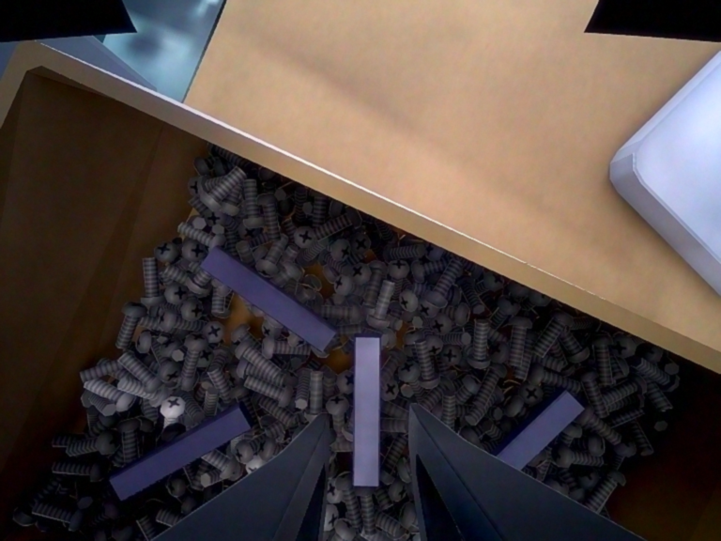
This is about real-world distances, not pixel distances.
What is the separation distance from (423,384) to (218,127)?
10.7 centimetres

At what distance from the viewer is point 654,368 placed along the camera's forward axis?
0.13 meters

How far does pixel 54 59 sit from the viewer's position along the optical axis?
65 mm

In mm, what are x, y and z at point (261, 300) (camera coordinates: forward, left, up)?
(128, 34, -10)

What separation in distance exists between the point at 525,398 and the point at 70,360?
156mm

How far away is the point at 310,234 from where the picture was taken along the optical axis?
135mm

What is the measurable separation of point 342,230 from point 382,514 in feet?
0.34

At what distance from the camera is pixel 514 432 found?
0.426 ft

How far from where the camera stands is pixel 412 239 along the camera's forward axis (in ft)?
0.50

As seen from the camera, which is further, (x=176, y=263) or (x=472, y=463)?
(x=176, y=263)

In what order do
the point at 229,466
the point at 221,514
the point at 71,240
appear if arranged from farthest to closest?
the point at 229,466 > the point at 71,240 > the point at 221,514

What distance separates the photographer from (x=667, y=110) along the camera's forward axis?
157mm

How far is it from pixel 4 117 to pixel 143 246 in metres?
0.07

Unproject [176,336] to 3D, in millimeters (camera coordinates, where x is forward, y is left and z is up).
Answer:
(146, 72, -26)

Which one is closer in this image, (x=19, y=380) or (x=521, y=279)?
(x=521, y=279)

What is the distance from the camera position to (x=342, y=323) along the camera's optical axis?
139mm

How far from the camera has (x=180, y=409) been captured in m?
0.14
